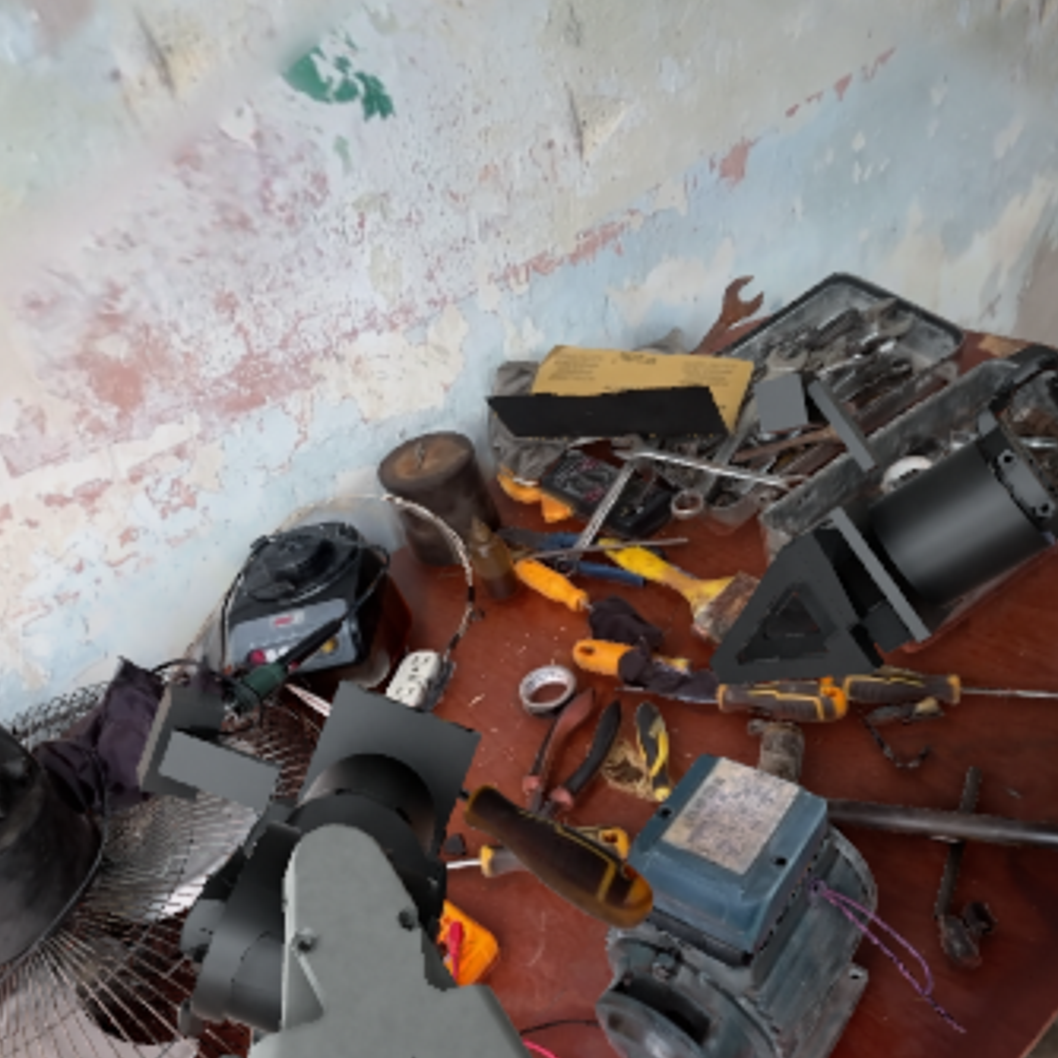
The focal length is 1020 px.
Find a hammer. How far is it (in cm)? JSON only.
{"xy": [980, 828], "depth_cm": 62.0}
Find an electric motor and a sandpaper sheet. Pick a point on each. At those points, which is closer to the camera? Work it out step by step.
Electric motor: at (714, 825), depth ~ 52.2 cm
Sandpaper sheet: at (609, 410), depth ~ 92.1 cm
Compare the depths: 52.2 < 92.1
Answer: electric motor
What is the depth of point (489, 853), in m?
0.690
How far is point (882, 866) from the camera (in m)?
0.643
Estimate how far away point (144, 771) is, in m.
0.437
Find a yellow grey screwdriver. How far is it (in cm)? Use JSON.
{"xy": [898, 692], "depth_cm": 72.2}
